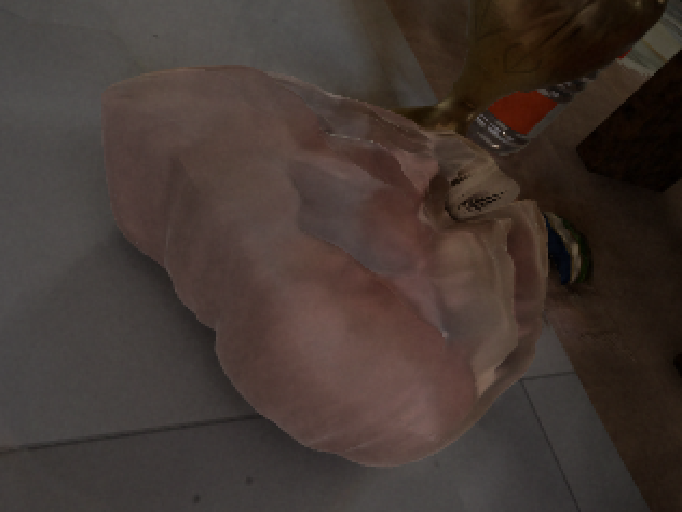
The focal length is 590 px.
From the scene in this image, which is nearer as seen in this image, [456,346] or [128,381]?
[456,346]

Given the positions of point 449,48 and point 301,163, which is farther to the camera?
point 449,48

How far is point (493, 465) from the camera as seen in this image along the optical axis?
33.7cm

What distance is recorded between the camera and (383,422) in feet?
0.71

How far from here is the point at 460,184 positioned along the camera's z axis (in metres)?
0.29

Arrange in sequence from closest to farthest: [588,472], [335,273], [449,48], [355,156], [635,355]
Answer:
1. [335,273]
2. [355,156]
3. [588,472]
4. [635,355]
5. [449,48]

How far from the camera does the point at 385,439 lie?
22.4cm

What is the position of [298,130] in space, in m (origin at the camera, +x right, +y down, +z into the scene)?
(-0.015, -0.049, 0.235)

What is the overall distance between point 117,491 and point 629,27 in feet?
1.13

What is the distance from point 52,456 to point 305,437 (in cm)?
9.4

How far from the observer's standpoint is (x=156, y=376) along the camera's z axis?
0.28 m

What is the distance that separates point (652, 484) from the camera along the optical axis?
1.285 ft

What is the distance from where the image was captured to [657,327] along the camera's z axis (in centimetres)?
52.2

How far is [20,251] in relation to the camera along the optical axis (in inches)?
11.02

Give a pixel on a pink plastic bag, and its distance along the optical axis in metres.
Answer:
(385, 264), 0.226 metres

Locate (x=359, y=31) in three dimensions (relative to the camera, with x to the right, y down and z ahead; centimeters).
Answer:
(2.1, -21.7, 56.8)

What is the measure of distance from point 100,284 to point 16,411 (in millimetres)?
67

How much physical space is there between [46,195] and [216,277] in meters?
0.12
